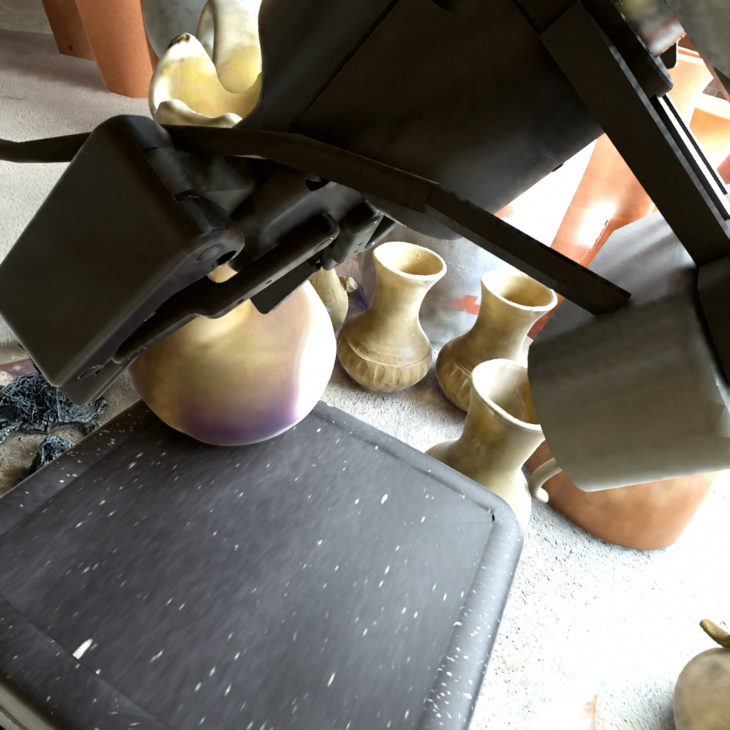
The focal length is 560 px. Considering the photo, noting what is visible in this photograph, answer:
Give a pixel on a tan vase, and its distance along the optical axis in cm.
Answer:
(381, 348), 92.0 cm

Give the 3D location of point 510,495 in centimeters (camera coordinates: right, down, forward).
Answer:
(17.7, 15.9, 68.7)

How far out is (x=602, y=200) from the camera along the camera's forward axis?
1155 mm

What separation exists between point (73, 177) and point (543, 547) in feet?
2.663

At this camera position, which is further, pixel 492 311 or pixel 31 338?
pixel 492 311

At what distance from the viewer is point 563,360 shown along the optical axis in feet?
0.281

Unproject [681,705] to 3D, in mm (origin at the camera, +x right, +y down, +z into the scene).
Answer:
(333, 359, 592)

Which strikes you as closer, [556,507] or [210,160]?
[210,160]

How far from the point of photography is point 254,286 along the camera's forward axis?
145 mm

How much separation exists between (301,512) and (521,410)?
14.84 inches

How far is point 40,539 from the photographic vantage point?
354 mm

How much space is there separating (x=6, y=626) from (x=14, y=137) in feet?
5.244

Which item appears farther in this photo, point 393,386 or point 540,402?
point 393,386

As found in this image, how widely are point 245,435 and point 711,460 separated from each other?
0.349 metres

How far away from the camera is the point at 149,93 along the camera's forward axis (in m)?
0.346

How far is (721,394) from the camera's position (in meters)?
0.073

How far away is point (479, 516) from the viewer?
1.451 ft

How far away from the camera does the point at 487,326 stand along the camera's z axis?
0.915 m
